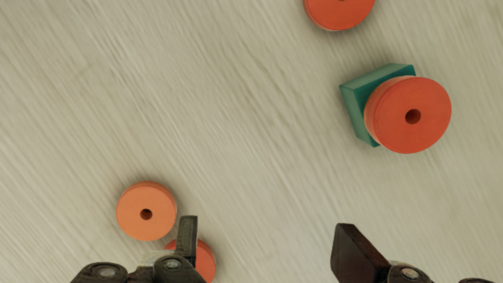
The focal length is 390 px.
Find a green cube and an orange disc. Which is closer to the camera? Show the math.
Green cube: at (358, 100), depth ≈ 20.0 cm
Orange disc: at (155, 198), depth ≈ 22.9 cm
Comparison: 20.0 < 22.9
Closer to the camera: green cube
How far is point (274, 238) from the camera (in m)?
0.249
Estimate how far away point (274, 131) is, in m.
0.229
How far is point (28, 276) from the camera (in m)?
0.255
